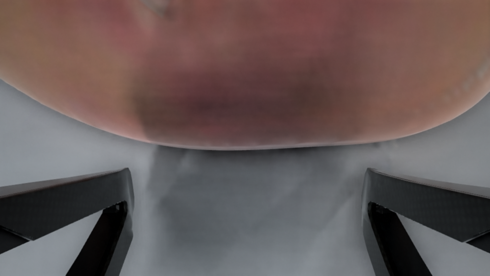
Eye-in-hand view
the point at column 450, row 168 above/below tool axis (wrist cam) (centimeters) = 0.1 up
TCP lateral offset to the point at column 450, row 168 (centimeters) = 7.3 right
the point at column 450, row 168 camera depth (centimeters) = 11.5
hand lateral shift for the point at column 111, row 126 (centimeters) = 4.4 left
the point at column 460, row 141 separation from fingertips (centimeters) = 8.0
the point at column 111, row 126 along-axis distance ahead of gripper (centimeters) = 0.7
Vertical direction from the gripper axis to the point at column 111, row 126 in wrist view = up
